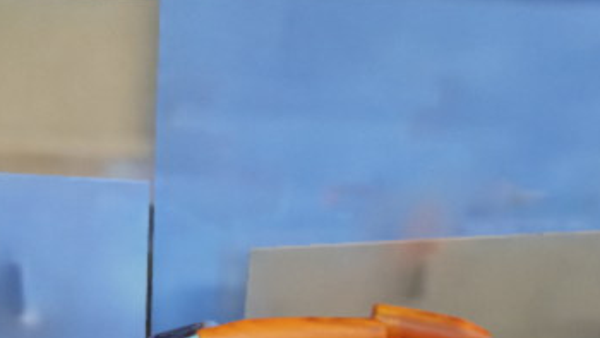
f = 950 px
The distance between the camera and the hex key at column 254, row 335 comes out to 43.8 centimeters.
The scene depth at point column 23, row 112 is 90.4 centimeters.
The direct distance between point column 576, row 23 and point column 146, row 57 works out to 38.3 centimeters.
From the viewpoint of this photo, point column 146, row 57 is 89.2 centimeters away.
